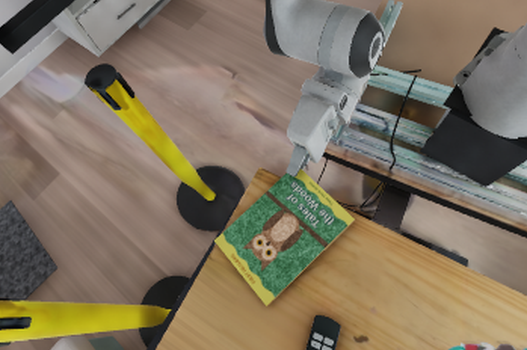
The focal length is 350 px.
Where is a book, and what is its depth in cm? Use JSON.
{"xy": [295, 231], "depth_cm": 55.6}
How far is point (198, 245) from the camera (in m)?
1.540
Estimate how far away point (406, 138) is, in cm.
81.4
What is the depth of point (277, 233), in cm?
56.1
